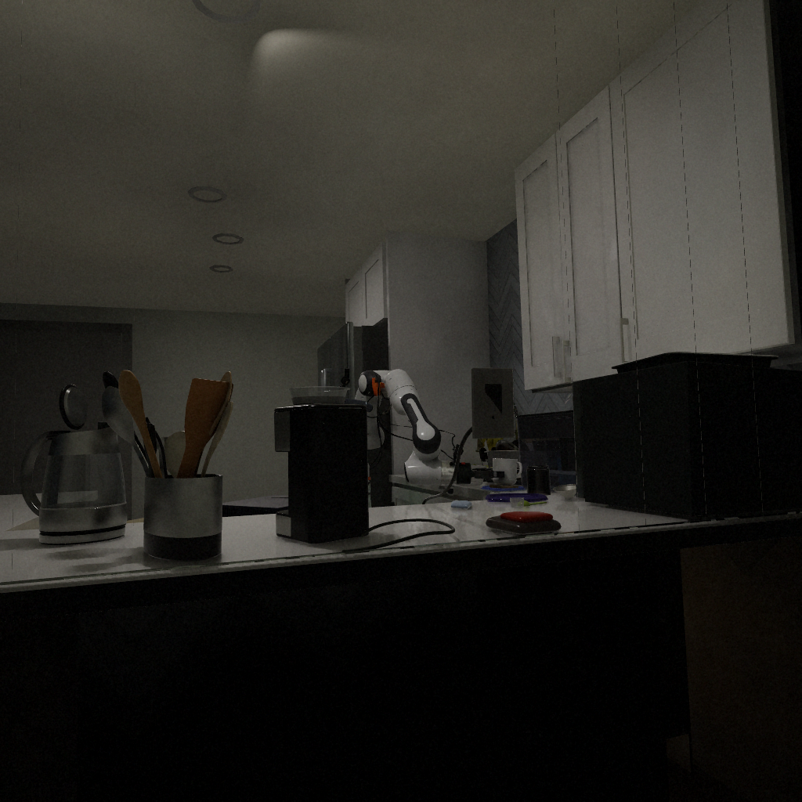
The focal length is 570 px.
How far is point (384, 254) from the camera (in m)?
3.203
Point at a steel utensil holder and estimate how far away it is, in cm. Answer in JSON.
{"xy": [193, 522], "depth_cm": 90.6}
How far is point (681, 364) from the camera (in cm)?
121.0
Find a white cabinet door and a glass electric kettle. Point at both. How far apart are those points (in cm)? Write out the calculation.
White cabinet door: pixel (532, 255), depth ≈ 226.6 cm
Glass electric kettle: pixel (98, 491), depth ≈ 112.4 cm
Offset in the image plane ≈ 134.1 cm
Depth offset = 226.6 − 112.4 = 114.2 cm
Straight-line distance = √(offset in the image plane² + depth offset²) = √(134.1² + 114.2²) = 176.1 cm
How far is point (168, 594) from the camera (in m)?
0.799
